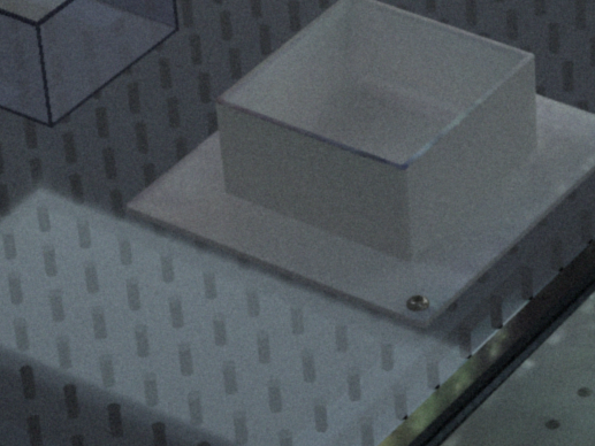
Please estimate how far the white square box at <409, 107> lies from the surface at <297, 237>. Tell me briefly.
I'd say 0.1 metres.

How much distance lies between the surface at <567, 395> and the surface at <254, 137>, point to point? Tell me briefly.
Just about 0.2 metres.

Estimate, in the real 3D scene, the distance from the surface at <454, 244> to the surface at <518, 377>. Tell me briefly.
Straight line: 0.1 metres.

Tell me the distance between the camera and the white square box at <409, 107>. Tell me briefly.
About 1.7 metres.

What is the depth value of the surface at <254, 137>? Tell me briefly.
Around 1.6 metres.

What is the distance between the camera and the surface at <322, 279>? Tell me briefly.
Approximately 1.6 metres.

